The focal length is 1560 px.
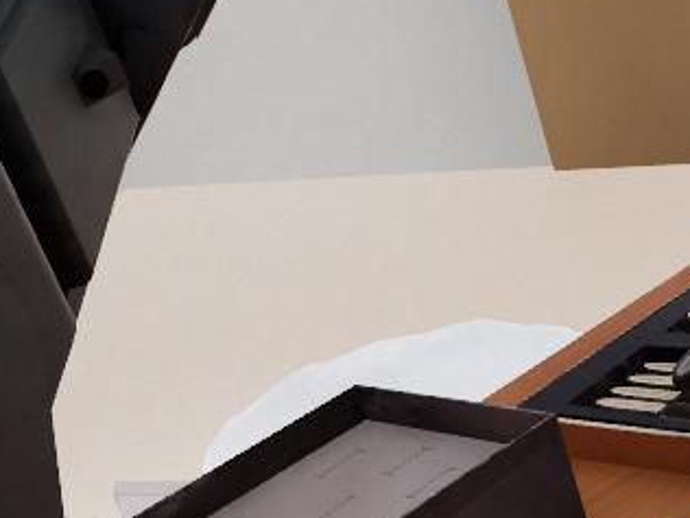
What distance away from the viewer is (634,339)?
686 millimetres

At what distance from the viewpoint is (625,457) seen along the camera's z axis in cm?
60.9

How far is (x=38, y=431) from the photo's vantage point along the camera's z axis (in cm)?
29.4

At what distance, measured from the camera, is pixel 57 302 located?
350 mm

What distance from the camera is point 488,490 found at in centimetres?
53.9

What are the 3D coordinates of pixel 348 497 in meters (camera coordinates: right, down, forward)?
(0.001, 0.089, 0.583)

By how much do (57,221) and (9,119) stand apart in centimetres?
2.8

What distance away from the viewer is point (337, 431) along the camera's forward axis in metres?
0.645

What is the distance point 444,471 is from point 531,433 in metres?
0.044

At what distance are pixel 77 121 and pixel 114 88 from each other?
0.058 ft

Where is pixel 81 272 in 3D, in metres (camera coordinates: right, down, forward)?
(-0.064, 0.003, 0.380)

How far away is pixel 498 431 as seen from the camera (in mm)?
586

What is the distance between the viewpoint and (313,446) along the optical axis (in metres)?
0.638

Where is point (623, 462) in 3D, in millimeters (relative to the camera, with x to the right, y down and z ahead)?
(110, 80, 611)

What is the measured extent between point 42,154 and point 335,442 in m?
0.296

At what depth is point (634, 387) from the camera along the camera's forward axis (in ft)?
2.141
